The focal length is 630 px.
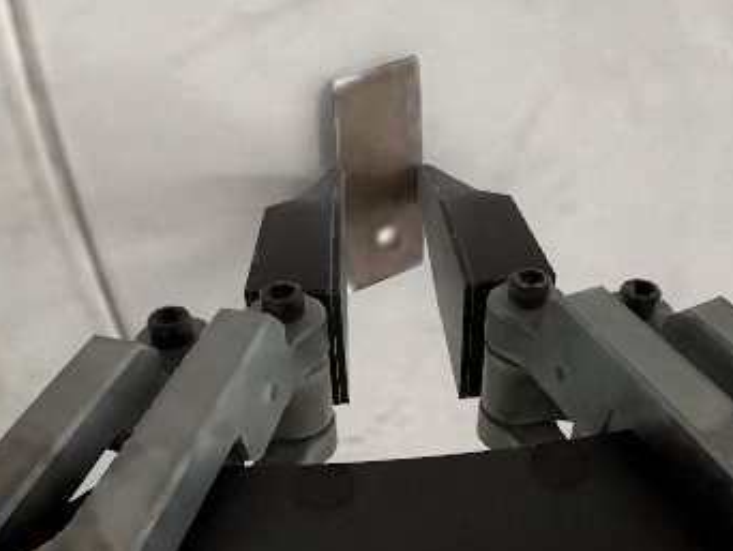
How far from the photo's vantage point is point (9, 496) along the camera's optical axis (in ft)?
0.134

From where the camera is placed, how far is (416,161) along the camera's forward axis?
0.133m

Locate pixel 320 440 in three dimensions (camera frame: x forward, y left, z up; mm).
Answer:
(80, 6, -21)

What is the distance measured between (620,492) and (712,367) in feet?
0.057

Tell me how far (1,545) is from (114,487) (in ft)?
0.034

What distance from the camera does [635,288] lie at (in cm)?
7.1

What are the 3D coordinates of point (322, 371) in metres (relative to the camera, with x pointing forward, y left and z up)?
(0.076, 0.005, -0.012)

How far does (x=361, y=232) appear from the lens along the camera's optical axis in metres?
0.142

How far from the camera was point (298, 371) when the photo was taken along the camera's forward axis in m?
0.071

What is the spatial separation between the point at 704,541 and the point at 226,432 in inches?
1.57

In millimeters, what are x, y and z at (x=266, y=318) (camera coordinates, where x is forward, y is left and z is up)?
(61, 10, -4)

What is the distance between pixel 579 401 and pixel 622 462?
0.45 inches

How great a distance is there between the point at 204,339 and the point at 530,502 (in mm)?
33

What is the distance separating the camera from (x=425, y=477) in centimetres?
5.2

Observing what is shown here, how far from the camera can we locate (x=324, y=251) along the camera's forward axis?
89 mm

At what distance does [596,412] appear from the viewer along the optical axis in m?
0.058

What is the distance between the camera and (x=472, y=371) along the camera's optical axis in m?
0.089

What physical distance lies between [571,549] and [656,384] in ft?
0.052
